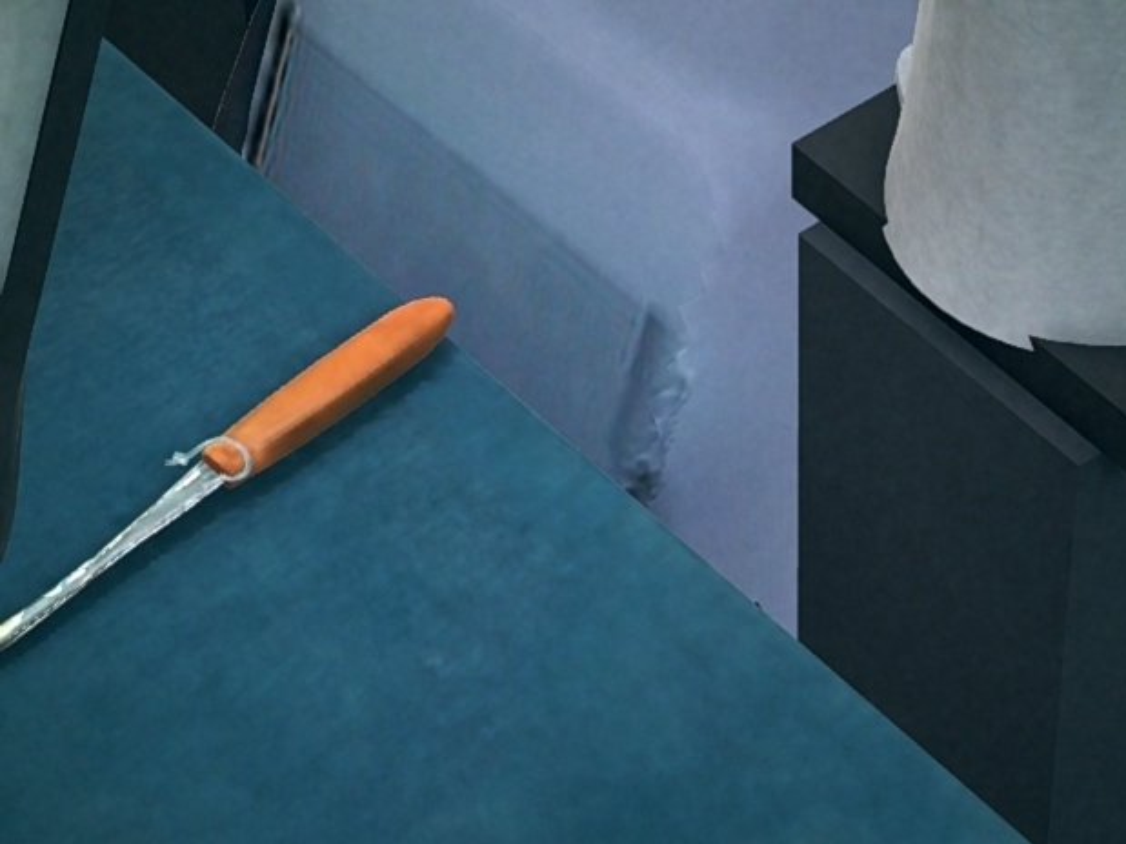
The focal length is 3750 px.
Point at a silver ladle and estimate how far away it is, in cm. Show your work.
Location: (353, 384)
Edges: (201, 444), (232, 488)
Apparent size = sqrt((232 - 201)^2 + (488 - 444)^2) = 54 px
True size ≈ 1.7 cm
Distance from the camera = focal length * true size / apparent size = 3750 * 1.7 / 54 = 118.1 cm
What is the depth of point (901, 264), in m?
1.24
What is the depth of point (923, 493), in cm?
129.7
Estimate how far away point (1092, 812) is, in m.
1.36
